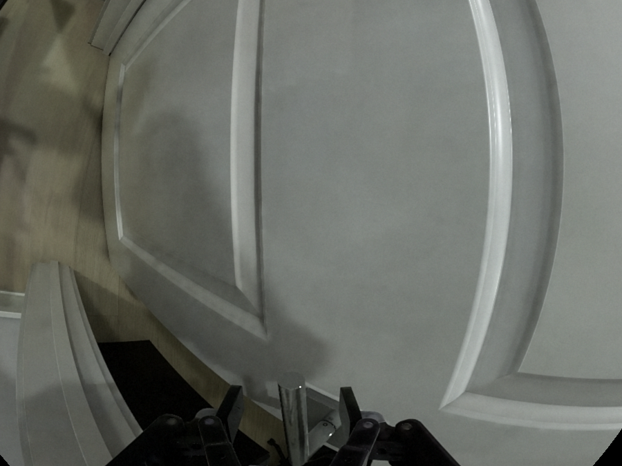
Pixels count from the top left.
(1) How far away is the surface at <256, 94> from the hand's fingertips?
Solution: 25.3 cm
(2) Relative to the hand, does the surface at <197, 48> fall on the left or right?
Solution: Left
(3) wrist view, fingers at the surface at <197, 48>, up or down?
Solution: Up
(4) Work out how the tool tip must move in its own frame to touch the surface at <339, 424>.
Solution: 4.2 cm to the right, 7.4 cm down, 5.2 cm forward
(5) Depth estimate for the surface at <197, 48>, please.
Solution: 29.4 cm
